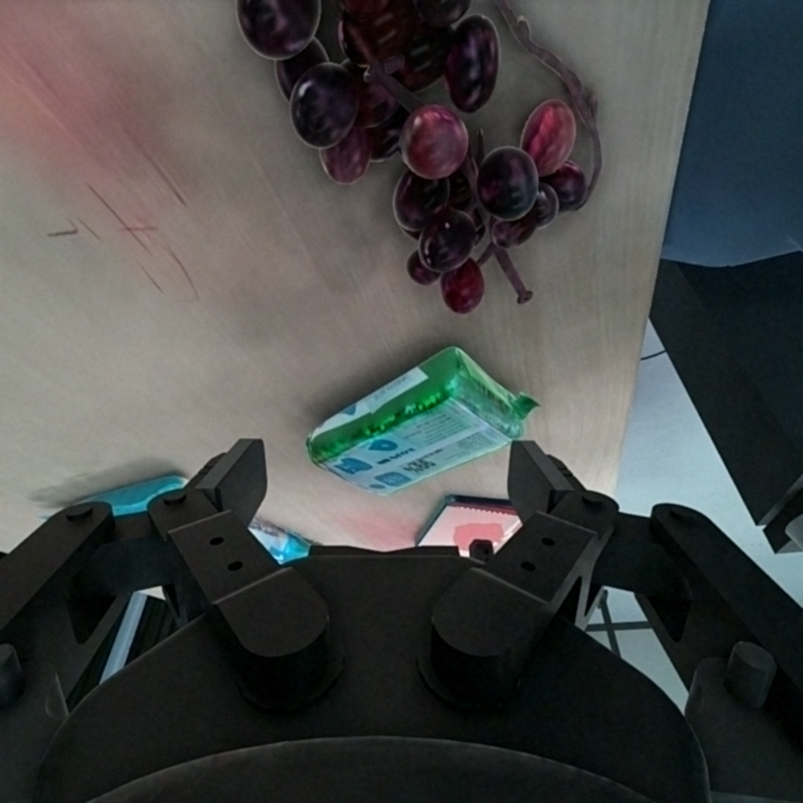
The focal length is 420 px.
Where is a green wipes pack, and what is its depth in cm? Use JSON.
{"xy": [449, 400], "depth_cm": 21.1}
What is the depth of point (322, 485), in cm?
36.8
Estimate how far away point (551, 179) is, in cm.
14.5
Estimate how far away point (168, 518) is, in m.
0.093
